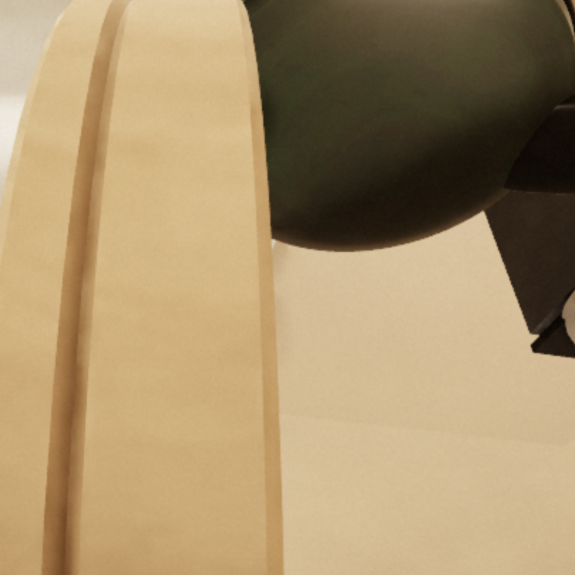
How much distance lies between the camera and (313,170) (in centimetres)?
22.0

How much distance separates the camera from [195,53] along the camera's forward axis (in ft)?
0.198

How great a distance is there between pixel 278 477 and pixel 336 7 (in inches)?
6.50

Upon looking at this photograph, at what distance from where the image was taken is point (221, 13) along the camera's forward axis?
2.67 inches

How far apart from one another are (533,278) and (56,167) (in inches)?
27.60

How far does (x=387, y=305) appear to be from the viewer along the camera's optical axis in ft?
6.195

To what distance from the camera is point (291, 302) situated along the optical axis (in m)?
1.845

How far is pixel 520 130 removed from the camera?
0.222m

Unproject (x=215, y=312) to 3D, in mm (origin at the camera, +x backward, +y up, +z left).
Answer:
(-45, -2, 4)

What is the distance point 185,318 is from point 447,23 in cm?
16.8

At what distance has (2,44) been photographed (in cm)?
42.5

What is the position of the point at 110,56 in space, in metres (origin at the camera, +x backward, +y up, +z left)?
(-0.062, 0.020, 0.015)

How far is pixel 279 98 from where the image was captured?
202 mm

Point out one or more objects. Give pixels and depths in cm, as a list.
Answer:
- round wooden lid (138, 515): 4.0 cm
